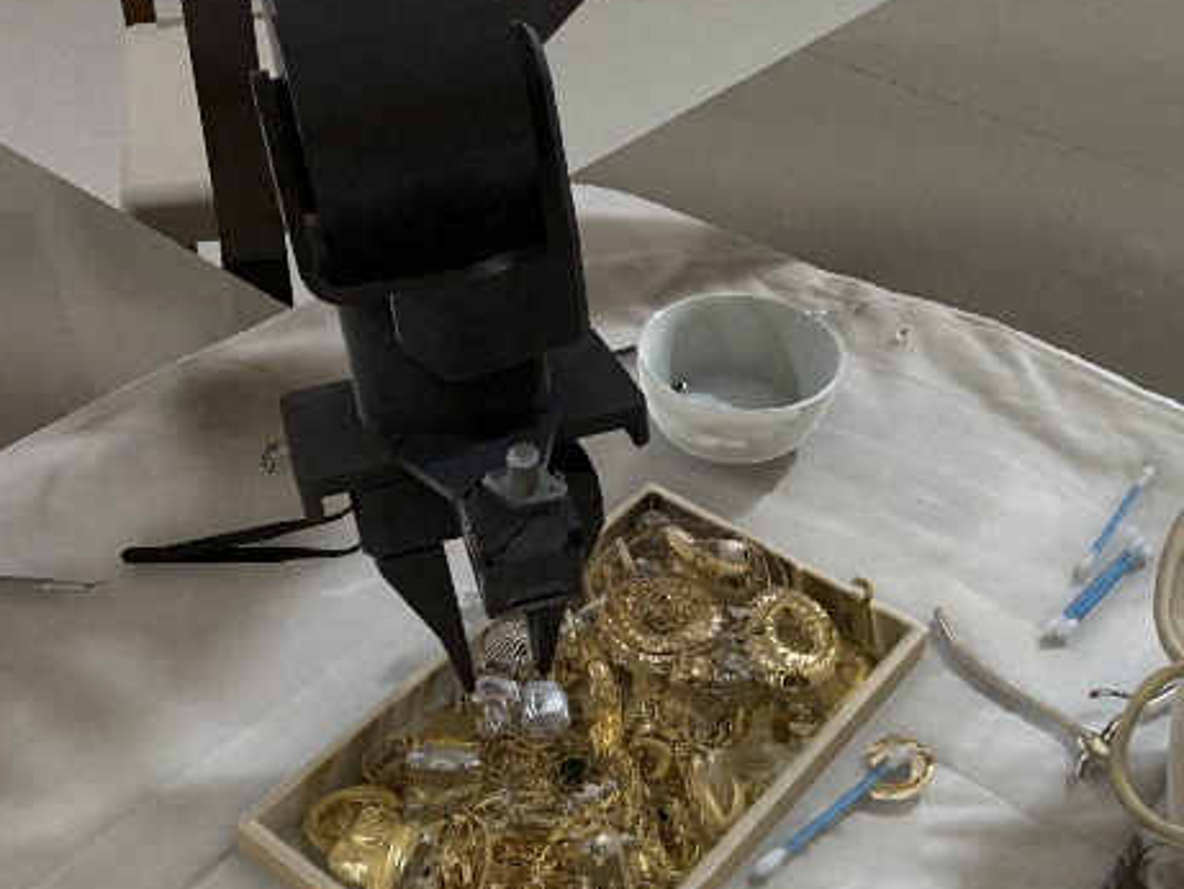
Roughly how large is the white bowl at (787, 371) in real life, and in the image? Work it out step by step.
True span ≈ 8.4 cm
Opposite edges: (639, 377), (839, 377)
Span in pixels = 839 − 639 = 200 px
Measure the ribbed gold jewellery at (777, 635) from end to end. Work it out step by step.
True span ≈ 3.4 cm
Opposite edges: (747, 620), (834, 664)
Span in pixels = √((834 − 747)² + (664 − 620)²) = 97 px
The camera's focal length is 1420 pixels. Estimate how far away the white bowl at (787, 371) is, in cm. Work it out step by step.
Distance = focal length × true span ÷ span in pixels = 1420 × 8.4 ÷ 200 = 59.6 cm
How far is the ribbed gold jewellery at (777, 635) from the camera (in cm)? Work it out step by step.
Distance = focal length × true span ÷ span in pixels = 1420 × 3.4 ÷ 97 = 49.8 cm
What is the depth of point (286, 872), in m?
0.44
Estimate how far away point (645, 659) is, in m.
0.50
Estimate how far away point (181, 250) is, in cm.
77.4
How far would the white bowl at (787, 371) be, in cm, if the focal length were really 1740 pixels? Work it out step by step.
Distance = focal length × true span ÷ span in pixels = 1740 × 8.4 ÷ 200 = 73.1 cm
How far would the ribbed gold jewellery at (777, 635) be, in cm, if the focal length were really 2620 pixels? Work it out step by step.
Distance = focal length × true span ÷ span in pixels = 2620 × 3.4 ÷ 97 = 91.8 cm
